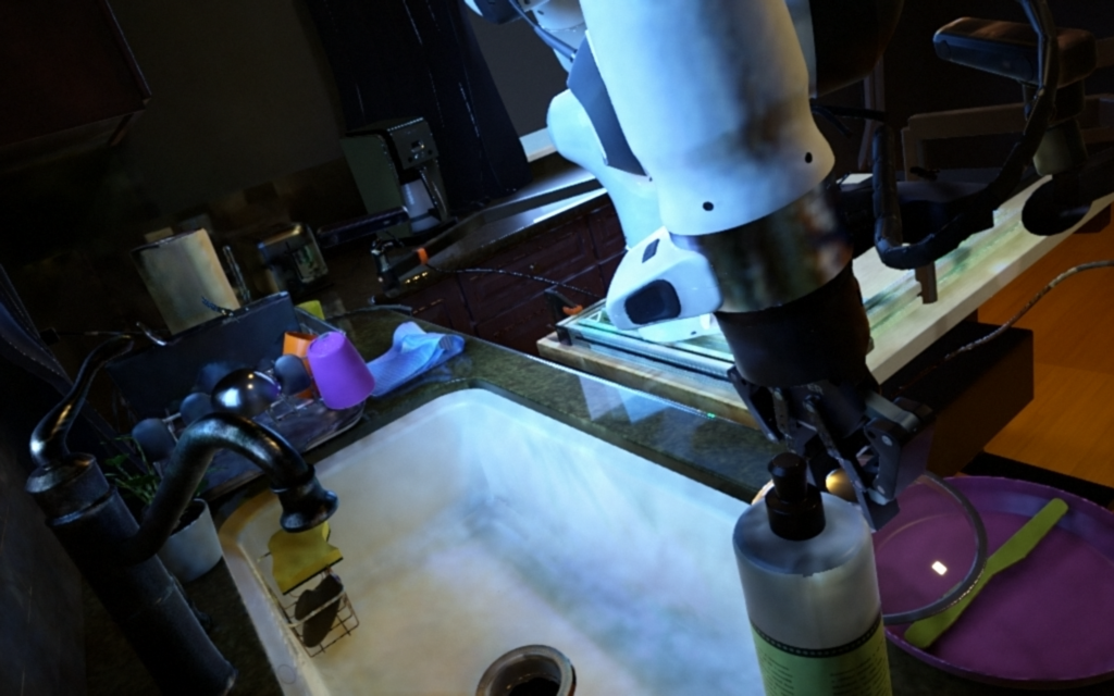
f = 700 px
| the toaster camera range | 185.6 cm |
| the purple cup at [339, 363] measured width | 6.8 cm |
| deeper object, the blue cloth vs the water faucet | the blue cloth |
